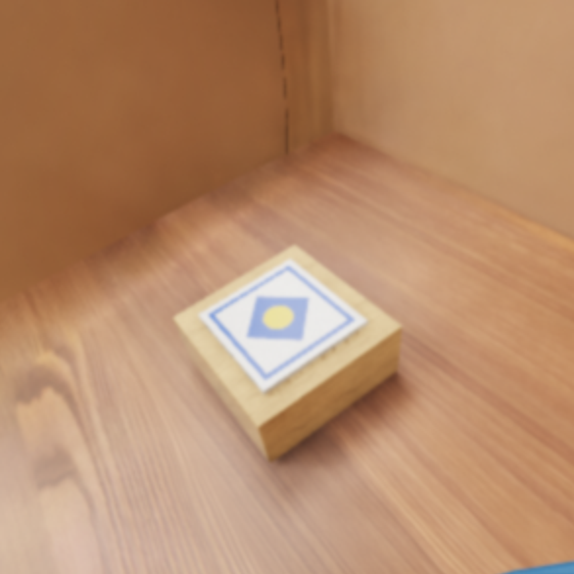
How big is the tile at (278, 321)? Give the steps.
Physical size ≈ 12.0 cm
Edge pixels: (231, 354), (328, 288)
Size in the image = √((328 − 231)² + (354 − 288)²) = 117 px
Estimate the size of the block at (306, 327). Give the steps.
Physical size ≈ 17.1 cm
Edge pixels: (217, 393), (356, 292)
Size in the image = √((356 − 217)² + (393 − 292)²) = 172 px
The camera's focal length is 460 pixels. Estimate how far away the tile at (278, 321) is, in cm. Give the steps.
Distance from the camera = focal length × physical size / size in the image = 460 × 12.0 / 117 = 47.2 cm
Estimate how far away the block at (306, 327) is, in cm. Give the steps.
Distance from the camera = focal length × physical size / size in the image = 460 × 17.1 / 172 = 45.7 cm
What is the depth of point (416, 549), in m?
0.37
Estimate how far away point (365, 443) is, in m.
0.43
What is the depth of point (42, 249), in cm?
67.1
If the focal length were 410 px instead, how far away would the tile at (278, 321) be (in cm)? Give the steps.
Distance from the camera = focal length × physical size / size in the image = 410 × 12.0 / 117 = 42.1 cm
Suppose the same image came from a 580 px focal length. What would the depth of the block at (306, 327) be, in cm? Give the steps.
Distance from the camera = focal length × physical size / size in the image = 580 × 17.1 / 172 = 57.7 cm
